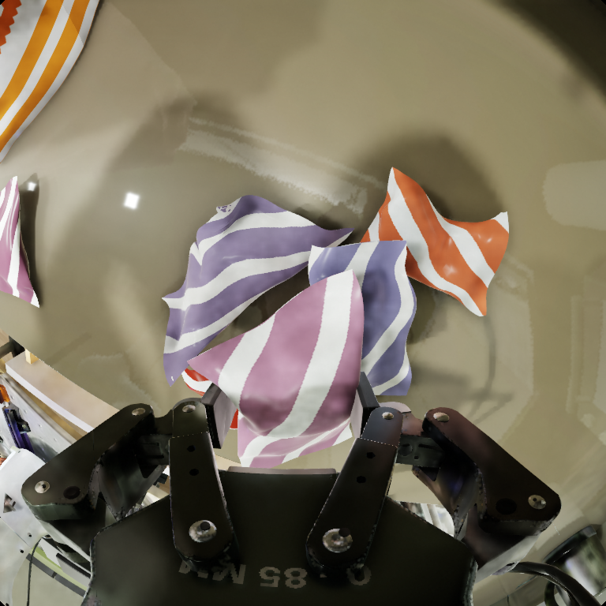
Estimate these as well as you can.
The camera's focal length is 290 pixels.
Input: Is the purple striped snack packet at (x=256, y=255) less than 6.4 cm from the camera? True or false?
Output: false
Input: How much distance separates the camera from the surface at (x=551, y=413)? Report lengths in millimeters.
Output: It's 209 mm away.
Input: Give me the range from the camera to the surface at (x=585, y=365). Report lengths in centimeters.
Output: About 19.2 cm.
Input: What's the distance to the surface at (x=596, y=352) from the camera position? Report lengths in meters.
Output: 0.187 m, roughly.
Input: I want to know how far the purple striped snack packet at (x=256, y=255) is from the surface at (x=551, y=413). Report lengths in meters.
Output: 0.317 m or so.
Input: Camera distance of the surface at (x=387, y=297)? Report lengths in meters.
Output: Around 0.132 m.
